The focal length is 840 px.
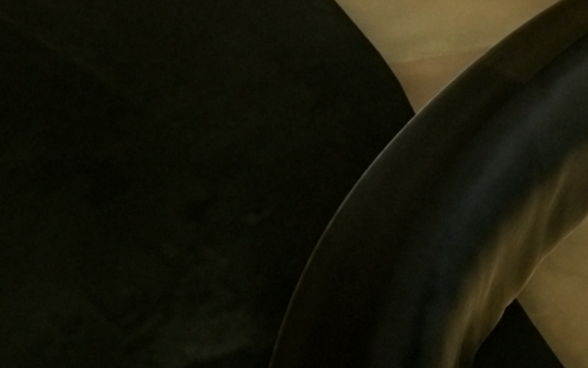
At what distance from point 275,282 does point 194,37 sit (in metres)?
0.064

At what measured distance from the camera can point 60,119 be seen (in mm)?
161

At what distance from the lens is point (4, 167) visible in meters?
0.152

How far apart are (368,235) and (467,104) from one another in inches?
1.13

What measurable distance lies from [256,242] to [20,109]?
0.163ft

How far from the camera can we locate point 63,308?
0.141m

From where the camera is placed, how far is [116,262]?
148 mm

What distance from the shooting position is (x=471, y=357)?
4.71 inches

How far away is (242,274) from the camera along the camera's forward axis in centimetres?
15.1

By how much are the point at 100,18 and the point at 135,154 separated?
0.145 ft

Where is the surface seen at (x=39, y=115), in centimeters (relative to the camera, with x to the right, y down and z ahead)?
(-4.6, -1.2, 16.1)

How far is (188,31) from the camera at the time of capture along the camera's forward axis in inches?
7.45

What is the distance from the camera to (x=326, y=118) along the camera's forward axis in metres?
0.175

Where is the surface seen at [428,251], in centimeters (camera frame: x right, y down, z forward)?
(1.6, 0.8, 9.8)

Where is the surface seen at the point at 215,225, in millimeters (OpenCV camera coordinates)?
(-14, 8, 156)

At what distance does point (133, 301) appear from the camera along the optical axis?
144 mm

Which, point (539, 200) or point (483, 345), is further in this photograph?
point (483, 345)
